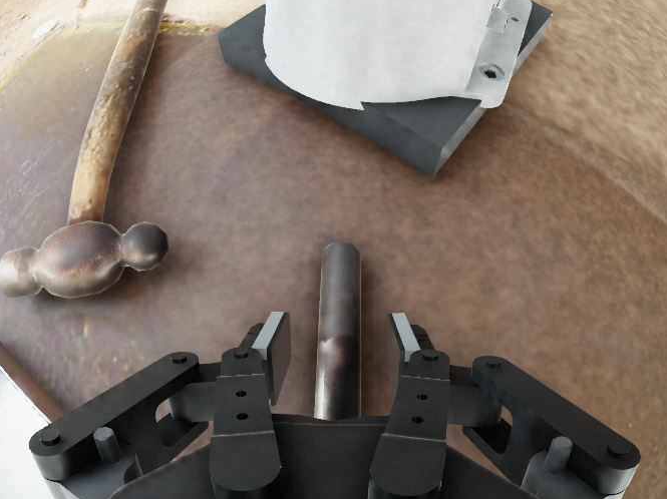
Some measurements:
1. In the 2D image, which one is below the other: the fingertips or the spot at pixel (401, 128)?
The fingertips.
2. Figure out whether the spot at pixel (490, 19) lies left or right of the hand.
Right.
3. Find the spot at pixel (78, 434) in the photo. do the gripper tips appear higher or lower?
Higher.
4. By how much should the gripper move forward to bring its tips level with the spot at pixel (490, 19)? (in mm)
Approx. 63 millimetres.
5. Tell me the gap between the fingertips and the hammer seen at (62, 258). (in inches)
Approx. 5.4 inches.
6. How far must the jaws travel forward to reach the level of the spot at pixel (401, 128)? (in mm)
Approx. 60 millimetres.
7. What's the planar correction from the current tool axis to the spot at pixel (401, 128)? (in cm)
Right 3.1 centimetres, then up 8.8 centimetres.
